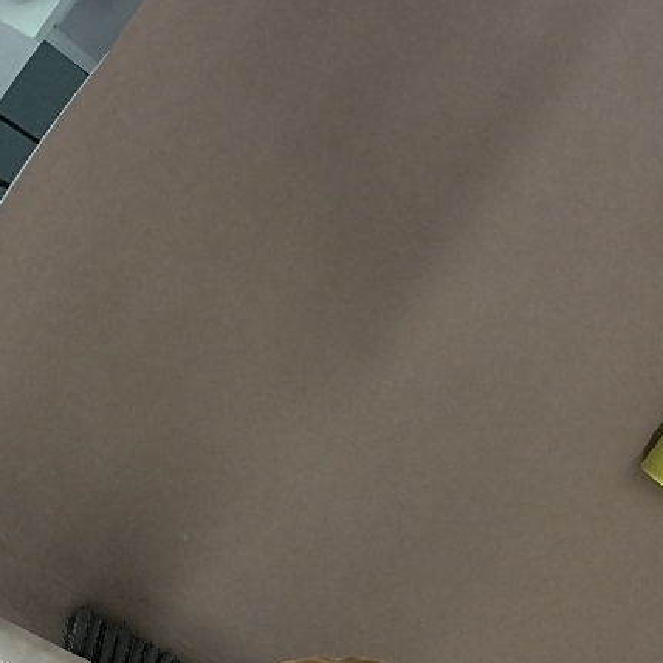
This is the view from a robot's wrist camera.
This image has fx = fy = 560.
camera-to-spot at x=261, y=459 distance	10 inches
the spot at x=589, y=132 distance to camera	9 inches
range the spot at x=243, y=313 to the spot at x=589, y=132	7 inches
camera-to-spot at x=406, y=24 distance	9 inches
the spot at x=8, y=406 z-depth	10 inches
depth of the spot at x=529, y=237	10 inches
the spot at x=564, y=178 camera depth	9 inches
